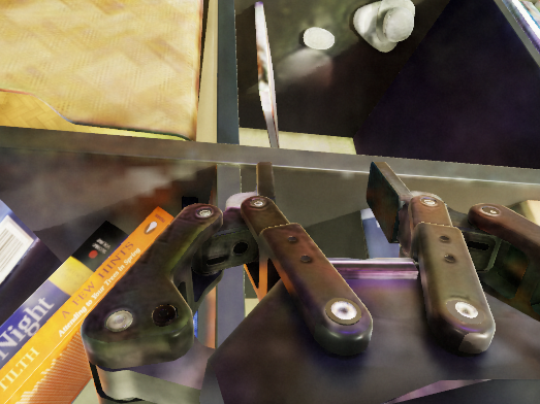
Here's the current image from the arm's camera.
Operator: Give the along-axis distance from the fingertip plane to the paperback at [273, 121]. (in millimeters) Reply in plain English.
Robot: The along-axis distance from the fingertips to the paperback at [273, 121] works out to 293 mm.
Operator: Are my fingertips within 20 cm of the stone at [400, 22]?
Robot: no
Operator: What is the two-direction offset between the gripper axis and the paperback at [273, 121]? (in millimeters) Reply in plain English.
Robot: Aligning the claw with the paperback at [273, 121] in gripper coordinates takes 8 mm to the left and 58 mm down.
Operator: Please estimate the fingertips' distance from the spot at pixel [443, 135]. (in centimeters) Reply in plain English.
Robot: The Euclidean distance from the gripper fingertips to the spot at pixel [443, 135] is 43.0 cm.
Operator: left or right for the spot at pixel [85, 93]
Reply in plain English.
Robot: To center on the spot at pixel [85, 93], the arm must translate left.
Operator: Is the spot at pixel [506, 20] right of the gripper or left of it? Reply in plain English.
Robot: Horizontally, the spot at pixel [506, 20] is offset from the gripper to the right.
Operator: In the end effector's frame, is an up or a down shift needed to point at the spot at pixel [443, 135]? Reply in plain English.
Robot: For pointing at the spot at pixel [443, 135], the required vertical shift in gripper coordinates is down.
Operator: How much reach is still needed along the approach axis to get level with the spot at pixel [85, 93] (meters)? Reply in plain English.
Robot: Looking down the gripper's axis, the fingertips are behind the spot at pixel [85, 93] by 0.089 m.
